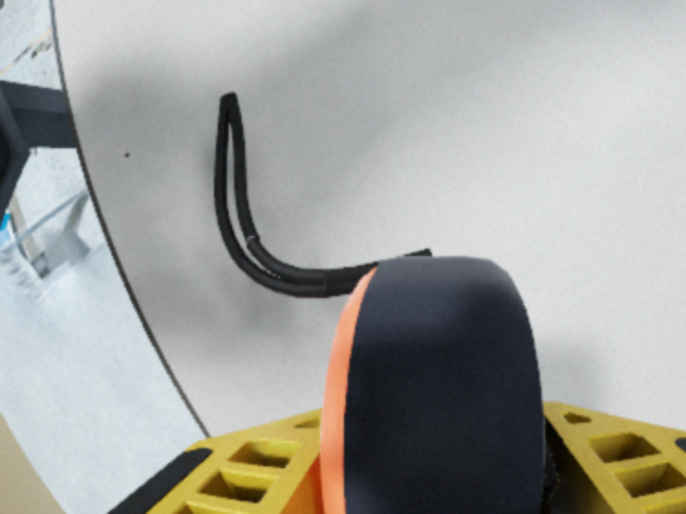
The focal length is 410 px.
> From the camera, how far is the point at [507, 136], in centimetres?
16.1 centimetres.
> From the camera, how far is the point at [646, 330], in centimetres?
15.9 centimetres.
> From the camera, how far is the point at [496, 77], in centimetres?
15.8 centimetres.
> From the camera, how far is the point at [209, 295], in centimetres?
20.4 centimetres.
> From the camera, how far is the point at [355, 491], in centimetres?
5.3 centimetres.
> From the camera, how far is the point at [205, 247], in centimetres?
20.0 centimetres.
